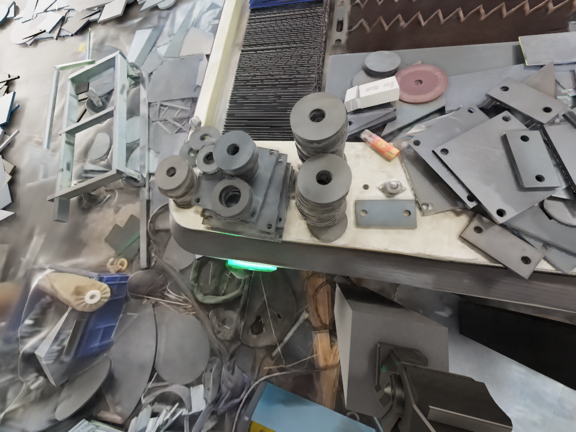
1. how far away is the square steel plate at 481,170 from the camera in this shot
Close to 34.0 centimeters.
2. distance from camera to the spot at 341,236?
Depth: 38.1 centimeters.
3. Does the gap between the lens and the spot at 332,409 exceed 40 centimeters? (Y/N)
Y
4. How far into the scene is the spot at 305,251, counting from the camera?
About 41.6 centimeters from the camera.
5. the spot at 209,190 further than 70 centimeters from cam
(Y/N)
N
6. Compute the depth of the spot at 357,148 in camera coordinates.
It's roughly 41.6 centimeters from the lens.
